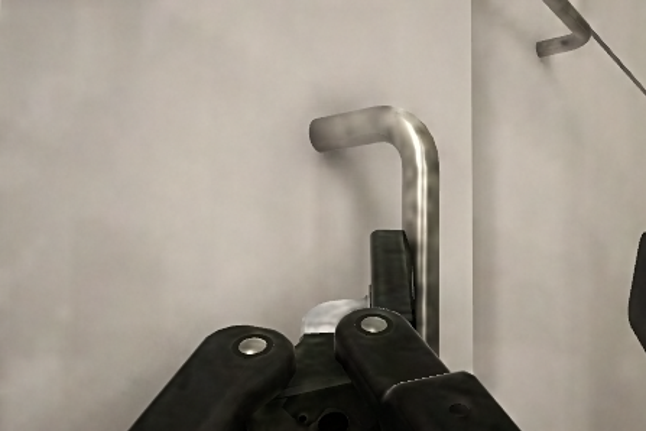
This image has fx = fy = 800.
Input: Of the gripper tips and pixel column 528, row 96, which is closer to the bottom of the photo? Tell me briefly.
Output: The gripper tips are closer to the bottom edge than pixel column 528, row 96.
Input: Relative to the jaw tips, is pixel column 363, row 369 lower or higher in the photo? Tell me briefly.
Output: Pixel column 363, row 369 is lower in the photo.
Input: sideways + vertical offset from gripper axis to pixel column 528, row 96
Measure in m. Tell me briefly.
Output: You'd move 0.047 m right and 0.020 m down.
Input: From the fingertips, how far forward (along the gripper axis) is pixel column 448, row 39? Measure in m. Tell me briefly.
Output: 0.091 m or so.
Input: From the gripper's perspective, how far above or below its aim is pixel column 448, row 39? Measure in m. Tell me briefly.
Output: 0.031 m up in the tool frame.
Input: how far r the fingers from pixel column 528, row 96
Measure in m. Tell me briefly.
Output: Distance is 0.233 m.
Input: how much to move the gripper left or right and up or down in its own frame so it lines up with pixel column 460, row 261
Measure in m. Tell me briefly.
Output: Move 0.004 m left and 0.027 m down.
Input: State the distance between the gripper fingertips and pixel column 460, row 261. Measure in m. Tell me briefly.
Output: roughly 0.065 m
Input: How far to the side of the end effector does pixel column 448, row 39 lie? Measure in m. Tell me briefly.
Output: Close to 0.007 m left.
